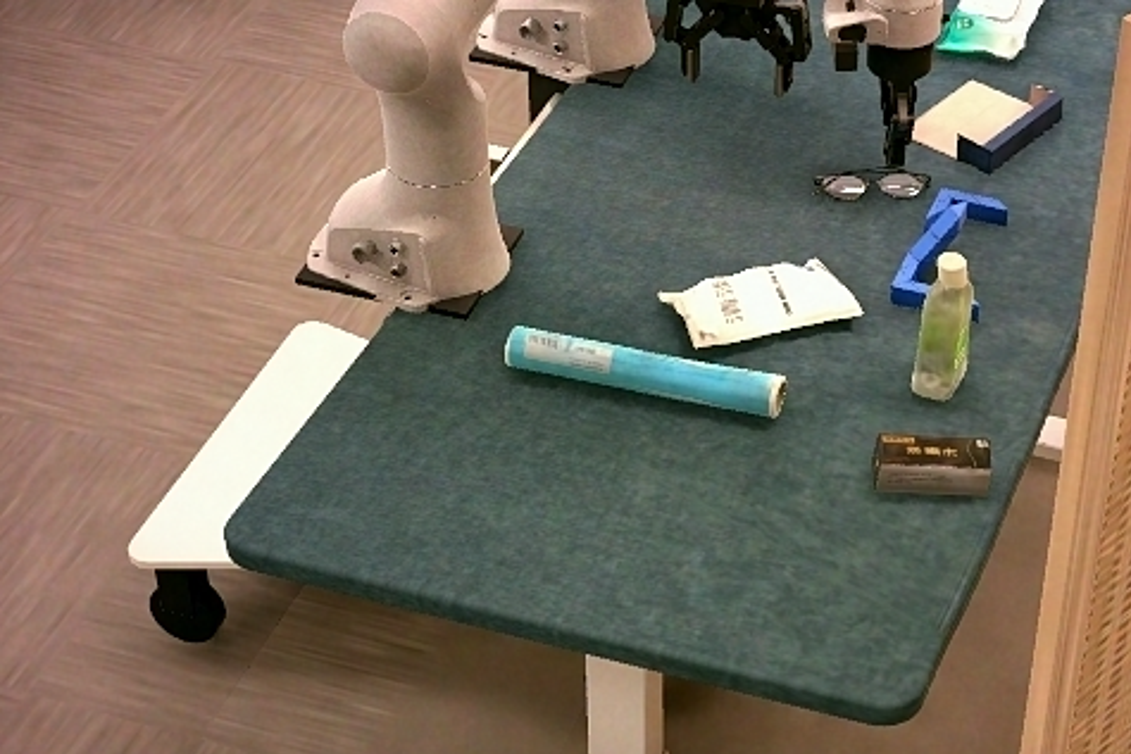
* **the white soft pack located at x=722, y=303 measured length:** 0.18m
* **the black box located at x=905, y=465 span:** 0.12m
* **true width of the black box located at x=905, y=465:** 0.06m
